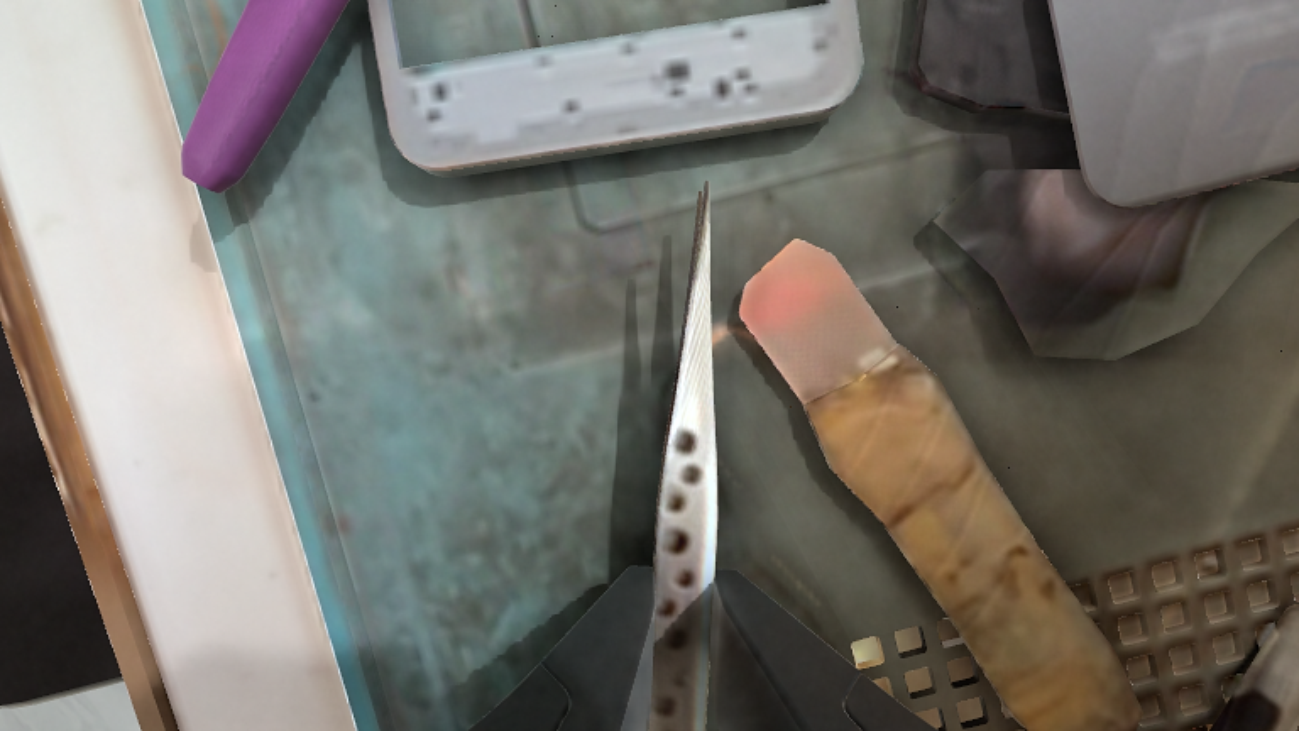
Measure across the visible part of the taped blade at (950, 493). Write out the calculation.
True size: about 2.0 cm
Edges: (889, 533), (989, 469)
Size in the image = sqrt((989 - 889)^2 + (533 - 469)^2) = 119 px
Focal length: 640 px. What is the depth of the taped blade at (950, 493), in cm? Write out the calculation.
Depth = focal length * true size / size in the image = 640 * 2.0 / 119 = 10.8 cm
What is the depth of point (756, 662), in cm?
7.3
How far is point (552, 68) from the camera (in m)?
0.099
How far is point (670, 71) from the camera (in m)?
0.099
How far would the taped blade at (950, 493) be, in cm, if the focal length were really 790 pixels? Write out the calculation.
Depth = focal length * true size / size in the image = 790 * 2.0 / 119 = 13.3 cm
